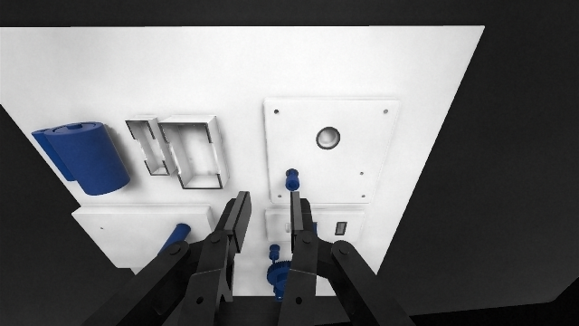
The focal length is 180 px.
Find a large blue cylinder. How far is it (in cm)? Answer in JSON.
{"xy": [98, 162], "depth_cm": 14.9}
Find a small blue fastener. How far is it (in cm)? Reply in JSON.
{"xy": [289, 184], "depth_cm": 16.5}
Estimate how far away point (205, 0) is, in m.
0.12
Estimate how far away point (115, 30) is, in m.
0.12
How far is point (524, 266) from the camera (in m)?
0.28
